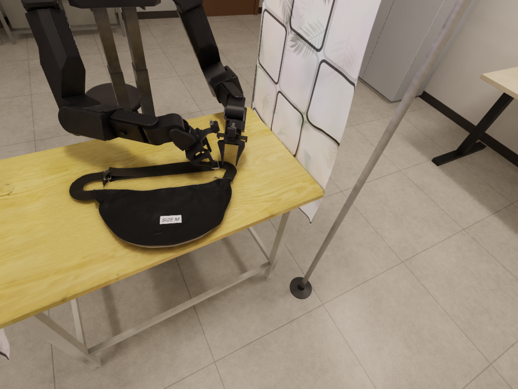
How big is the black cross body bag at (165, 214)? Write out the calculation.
True size ≈ 34.6 cm
Edge pixels: (103, 221), (226, 208)
Apparent size = √((226 - 103)² + (221 - 208)²) = 124 px
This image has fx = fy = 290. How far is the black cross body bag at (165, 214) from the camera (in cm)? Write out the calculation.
Distance from the camera = focal length · true size / apparent size = 290 · 34.6 / 124 = 80.9 cm
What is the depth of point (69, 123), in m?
0.879
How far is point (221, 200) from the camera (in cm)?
92.4
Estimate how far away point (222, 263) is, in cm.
160.4
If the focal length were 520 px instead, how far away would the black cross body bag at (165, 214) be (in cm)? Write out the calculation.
Distance from the camera = focal length · true size / apparent size = 520 · 34.6 / 124 = 145.1 cm
